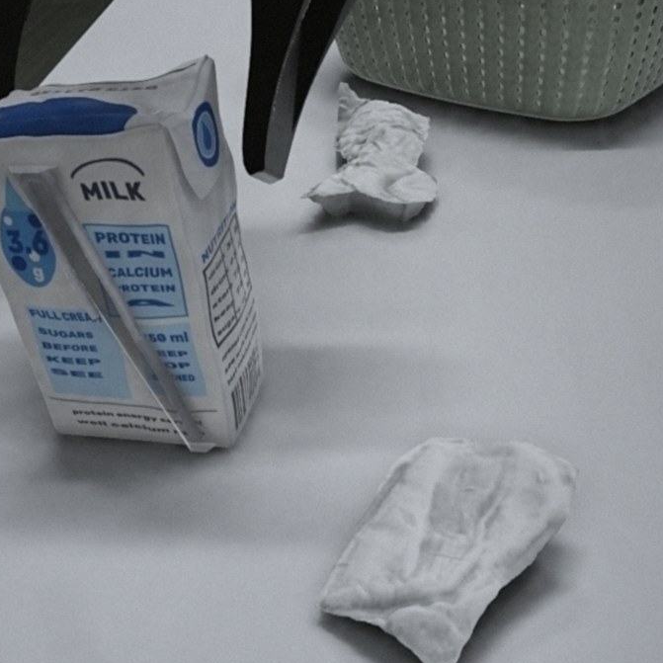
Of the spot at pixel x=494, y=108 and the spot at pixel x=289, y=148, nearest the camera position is the spot at pixel x=289, y=148.
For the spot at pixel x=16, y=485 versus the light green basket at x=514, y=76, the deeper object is the light green basket at x=514, y=76.
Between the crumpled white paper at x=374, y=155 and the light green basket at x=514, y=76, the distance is 9.0 centimetres.
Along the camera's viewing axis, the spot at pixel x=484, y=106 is 49.4 centimetres out.
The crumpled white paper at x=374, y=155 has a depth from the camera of 43.4 centimetres.
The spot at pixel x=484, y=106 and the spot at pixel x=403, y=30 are 5.8 centimetres apart.
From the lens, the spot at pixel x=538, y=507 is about 23.9 centimetres away.
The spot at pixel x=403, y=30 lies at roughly 49.4 centimetres from the camera.
